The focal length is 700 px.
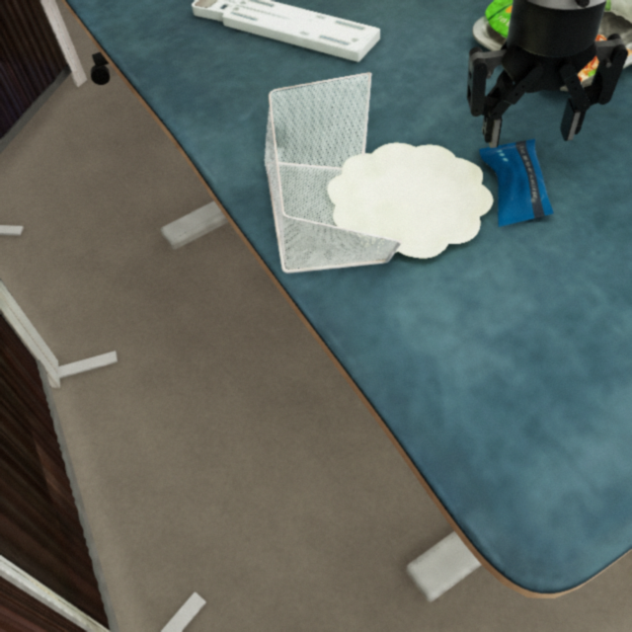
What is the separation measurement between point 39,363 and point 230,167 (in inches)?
32.14

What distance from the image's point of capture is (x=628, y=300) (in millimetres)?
665

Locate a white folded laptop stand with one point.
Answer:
[346,45]

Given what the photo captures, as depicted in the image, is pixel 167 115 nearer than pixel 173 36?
Yes

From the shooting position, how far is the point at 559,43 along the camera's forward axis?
584 mm

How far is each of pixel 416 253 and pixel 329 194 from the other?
0.407 ft

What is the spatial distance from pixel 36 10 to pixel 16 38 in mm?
118

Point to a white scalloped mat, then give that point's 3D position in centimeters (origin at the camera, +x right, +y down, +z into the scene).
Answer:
[398,205], at (8.8, -11.8, 75.6)

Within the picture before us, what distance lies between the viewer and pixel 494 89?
674 mm

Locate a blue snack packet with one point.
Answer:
[521, 181]

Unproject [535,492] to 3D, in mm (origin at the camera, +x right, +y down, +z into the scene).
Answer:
(176, 141, 565)

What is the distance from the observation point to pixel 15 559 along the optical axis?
84.5 centimetres

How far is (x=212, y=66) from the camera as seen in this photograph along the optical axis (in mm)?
938

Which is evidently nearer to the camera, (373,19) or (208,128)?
(208,128)

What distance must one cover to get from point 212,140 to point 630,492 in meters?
0.590

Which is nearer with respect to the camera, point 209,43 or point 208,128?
point 208,128

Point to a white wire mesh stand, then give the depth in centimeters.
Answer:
(278, 227), 75.1 centimeters

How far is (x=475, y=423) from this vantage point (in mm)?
605

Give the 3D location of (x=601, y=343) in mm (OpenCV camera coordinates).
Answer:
(260, 25, 640)

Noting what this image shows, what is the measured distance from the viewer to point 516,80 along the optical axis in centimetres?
64.4

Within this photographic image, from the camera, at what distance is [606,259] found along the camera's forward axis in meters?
0.696
